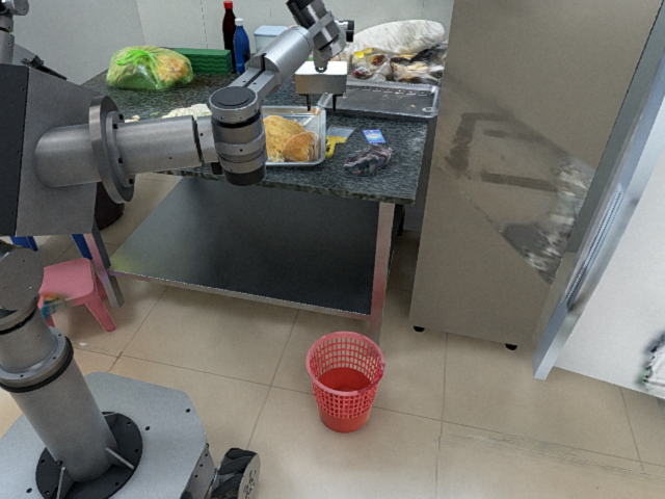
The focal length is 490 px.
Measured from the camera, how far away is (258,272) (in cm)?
190.2

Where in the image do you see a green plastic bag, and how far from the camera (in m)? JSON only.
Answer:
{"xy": [139, 63], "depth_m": 1.728}

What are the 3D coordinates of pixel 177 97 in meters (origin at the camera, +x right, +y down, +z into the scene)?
(-0.548, -0.537, 1.717)

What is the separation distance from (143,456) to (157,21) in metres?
1.763

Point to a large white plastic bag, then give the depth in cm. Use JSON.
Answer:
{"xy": [418, 36], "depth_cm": 176.5}

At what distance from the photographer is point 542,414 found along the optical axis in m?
1.677

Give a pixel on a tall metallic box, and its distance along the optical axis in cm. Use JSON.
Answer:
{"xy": [498, 190], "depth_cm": 143.7}

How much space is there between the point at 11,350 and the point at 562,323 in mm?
1518

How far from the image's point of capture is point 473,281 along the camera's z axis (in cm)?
166.1

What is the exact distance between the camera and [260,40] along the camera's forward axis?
186.8 centimetres

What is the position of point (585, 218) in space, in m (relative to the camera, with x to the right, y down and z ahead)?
(1.125, -0.136, 2.230)

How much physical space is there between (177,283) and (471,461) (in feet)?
3.925

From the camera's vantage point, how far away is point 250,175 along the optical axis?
817 mm

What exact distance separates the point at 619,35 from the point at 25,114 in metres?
1.208

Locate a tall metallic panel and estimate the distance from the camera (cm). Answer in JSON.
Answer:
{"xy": [647, 138], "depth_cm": 120.8}

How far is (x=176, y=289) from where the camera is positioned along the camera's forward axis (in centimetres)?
212.6

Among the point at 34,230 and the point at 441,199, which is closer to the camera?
the point at 34,230

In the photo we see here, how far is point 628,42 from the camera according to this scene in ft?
3.726

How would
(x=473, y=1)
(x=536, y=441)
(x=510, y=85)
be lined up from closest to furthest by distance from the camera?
(x=473, y=1) → (x=510, y=85) → (x=536, y=441)

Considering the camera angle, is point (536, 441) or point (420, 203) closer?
point (536, 441)

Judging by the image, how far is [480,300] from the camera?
170.6cm

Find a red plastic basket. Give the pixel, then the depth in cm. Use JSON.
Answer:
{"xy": [344, 389], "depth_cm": 173.8}
